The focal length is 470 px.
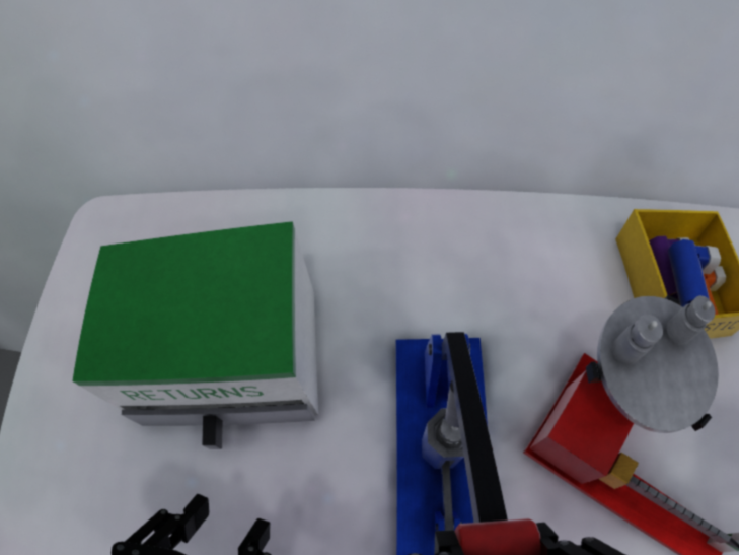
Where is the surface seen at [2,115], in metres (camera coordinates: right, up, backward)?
(-0.443, 0.196, -0.418)

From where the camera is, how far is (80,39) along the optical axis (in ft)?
1.138

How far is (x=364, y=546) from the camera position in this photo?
13.06 inches

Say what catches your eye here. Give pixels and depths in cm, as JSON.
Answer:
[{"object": "scale", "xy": [581, 406], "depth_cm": 32.4}, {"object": "canister", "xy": [646, 325], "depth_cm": 25.7}, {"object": "drawer box", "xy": [250, 323], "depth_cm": 31.2}]

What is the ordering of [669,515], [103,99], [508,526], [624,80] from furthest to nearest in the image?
1. [103,99]
2. [624,80]
3. [669,515]
4. [508,526]

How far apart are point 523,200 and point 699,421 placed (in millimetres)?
311

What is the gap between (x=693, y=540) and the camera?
0.297m

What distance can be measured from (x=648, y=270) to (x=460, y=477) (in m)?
0.265

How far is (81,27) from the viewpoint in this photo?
13.24 inches

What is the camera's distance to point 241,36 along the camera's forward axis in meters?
0.360

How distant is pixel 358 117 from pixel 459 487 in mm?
350

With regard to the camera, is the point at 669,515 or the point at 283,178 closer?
the point at 669,515

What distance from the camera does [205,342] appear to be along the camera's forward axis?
0.305m

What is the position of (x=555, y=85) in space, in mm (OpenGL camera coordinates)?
(174, 179, -388)

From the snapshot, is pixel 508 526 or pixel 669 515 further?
pixel 669 515

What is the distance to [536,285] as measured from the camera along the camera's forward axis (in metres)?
0.446

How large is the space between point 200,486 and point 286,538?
0.088 metres

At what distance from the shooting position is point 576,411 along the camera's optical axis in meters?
0.322
